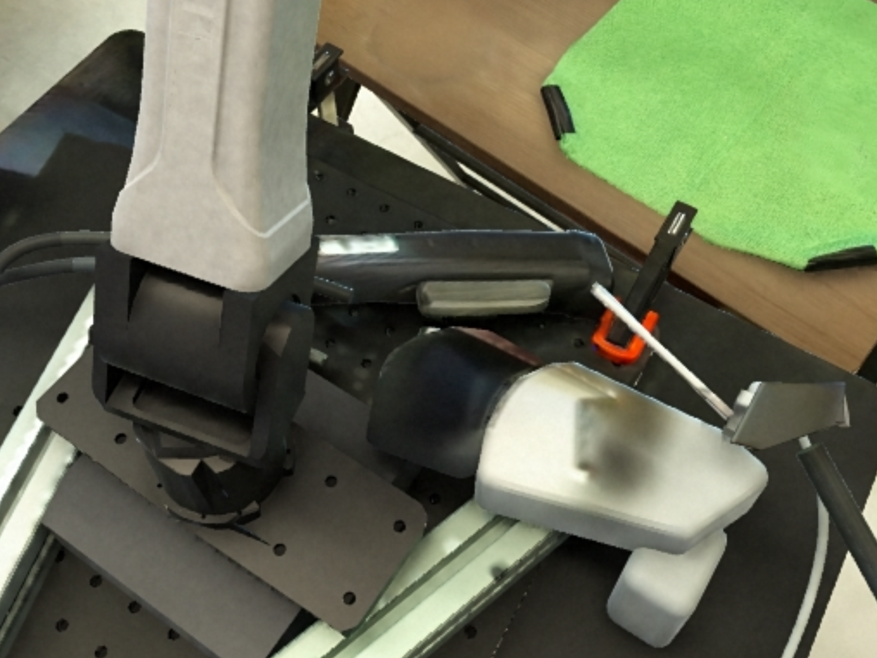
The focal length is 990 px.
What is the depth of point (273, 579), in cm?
45.4
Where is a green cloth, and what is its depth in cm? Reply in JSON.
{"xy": [679, 80], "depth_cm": 77.1}
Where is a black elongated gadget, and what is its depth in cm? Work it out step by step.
Position in the image: (477, 284)
Edge pixels: (463, 315), (465, 230)
Apparent size = √((465 − 463)² + (315 − 230)²) = 85 px
Physical size ≈ 4.9 cm
Depth = focal length × physical size / apparent size = 990 × 4.9 / 85 = 57.1 cm
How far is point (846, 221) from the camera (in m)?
0.694
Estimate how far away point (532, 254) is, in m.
0.563
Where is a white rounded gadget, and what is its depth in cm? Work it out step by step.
Position in the image: (558, 455)
Edge pixels: (437, 331), (726, 538)
Apparent size = √((726 − 437)² + (538 − 331)²) = 355 px
Physical size ≈ 17.2 cm
Depth = focal length × physical size / apparent size = 990 × 17.2 / 355 = 48.0 cm
